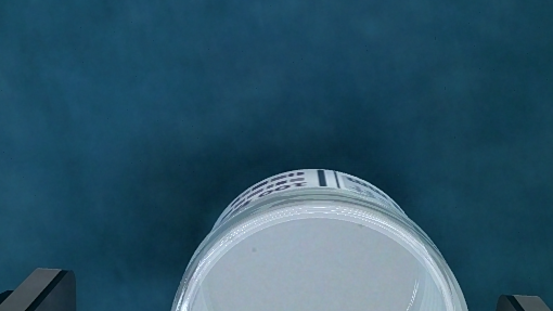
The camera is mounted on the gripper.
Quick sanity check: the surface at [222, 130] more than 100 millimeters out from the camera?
Yes.
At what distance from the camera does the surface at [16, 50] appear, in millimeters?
170 millimeters.
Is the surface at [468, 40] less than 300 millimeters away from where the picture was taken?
Yes.
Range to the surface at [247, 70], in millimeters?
169 millimeters.
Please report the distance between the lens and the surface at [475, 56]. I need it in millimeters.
168 millimeters.
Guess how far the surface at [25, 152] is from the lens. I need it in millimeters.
175 millimeters.
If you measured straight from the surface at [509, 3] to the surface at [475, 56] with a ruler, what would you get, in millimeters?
14 millimeters.
